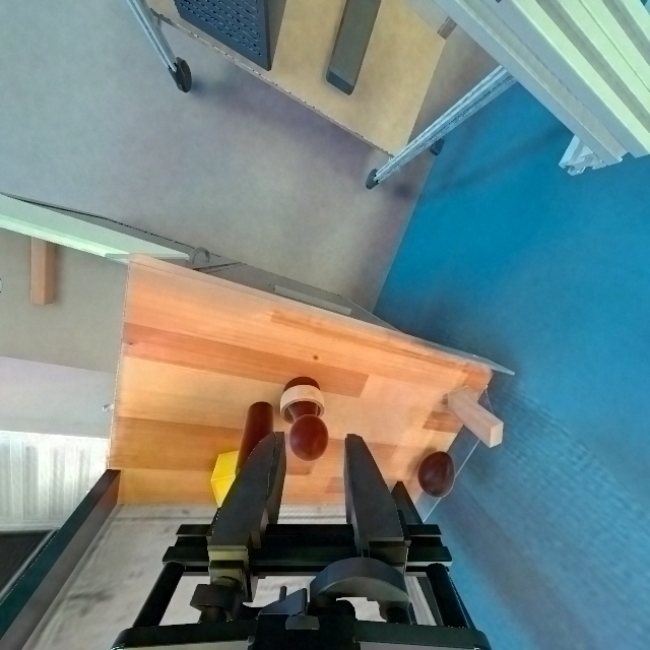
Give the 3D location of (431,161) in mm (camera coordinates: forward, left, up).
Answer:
(674, -350, 538)

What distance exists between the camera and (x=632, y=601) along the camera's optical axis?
0.19 m

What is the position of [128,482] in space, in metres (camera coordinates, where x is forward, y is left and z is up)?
(0.203, 0.196, -0.157)

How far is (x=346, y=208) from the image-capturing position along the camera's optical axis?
2.181 ft

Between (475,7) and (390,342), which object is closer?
(475,7)

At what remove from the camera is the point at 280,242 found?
25.78 inches

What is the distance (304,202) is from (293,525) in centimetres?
72.1

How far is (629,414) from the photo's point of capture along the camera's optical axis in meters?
0.21

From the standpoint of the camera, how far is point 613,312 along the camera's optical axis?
0.23 meters

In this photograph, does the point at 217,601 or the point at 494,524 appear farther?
the point at 494,524

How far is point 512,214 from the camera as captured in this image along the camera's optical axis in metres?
0.36

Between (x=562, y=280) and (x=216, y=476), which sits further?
(x=562, y=280)

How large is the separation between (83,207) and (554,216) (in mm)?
1006

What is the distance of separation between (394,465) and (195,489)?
24.4 cm

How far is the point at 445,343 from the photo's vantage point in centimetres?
42.6

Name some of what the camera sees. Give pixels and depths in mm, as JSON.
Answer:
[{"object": "dark brown egg", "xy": [439, 484], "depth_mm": 252}, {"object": "light tan ring", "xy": [301, 393], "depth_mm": 183}]

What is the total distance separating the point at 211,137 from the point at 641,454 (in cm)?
93.6

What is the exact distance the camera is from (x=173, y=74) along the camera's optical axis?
44.5cm
